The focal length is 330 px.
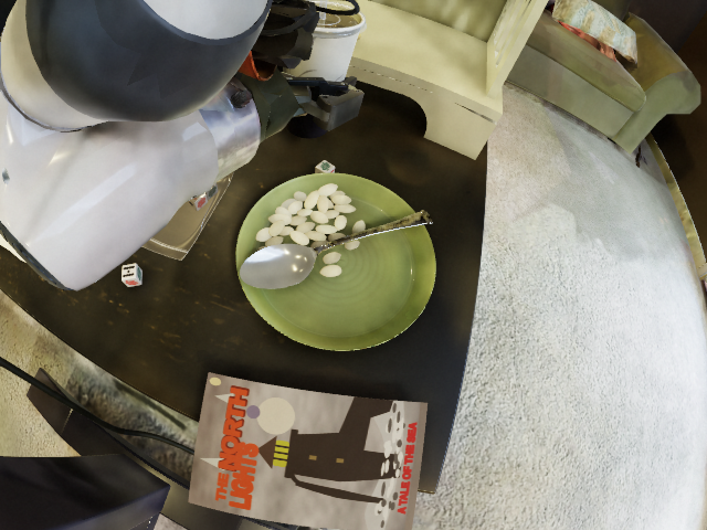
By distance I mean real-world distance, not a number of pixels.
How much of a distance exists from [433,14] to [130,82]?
1.952 ft

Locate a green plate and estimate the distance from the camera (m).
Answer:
(386,275), 0.318 m

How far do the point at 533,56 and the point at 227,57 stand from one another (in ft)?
5.46

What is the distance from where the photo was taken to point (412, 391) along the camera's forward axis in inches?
10.76

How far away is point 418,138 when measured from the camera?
42.8 cm

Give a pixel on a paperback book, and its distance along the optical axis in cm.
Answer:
(257, 443), 21.3 cm

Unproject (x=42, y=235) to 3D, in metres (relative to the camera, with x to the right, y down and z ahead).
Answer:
(-0.143, -0.013, 0.106)

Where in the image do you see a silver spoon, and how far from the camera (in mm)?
(289, 267), 298 mm

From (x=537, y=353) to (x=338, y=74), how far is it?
2.540ft

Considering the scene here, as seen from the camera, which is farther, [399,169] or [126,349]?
[399,169]

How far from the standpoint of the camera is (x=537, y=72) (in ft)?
4.05

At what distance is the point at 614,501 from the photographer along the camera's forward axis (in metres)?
0.56

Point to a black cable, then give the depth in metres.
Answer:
(45,388), 0.256 metres

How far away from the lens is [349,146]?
0.40m

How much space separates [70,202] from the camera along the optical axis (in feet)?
0.38

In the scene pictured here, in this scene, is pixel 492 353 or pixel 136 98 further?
pixel 492 353

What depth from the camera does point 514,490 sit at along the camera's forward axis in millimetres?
572

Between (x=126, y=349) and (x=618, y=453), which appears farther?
(x=618, y=453)

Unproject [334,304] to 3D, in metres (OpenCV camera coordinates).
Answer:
(-0.017, 0.035, 0.295)

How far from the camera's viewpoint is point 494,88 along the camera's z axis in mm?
355

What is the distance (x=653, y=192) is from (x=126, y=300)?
219.9 centimetres
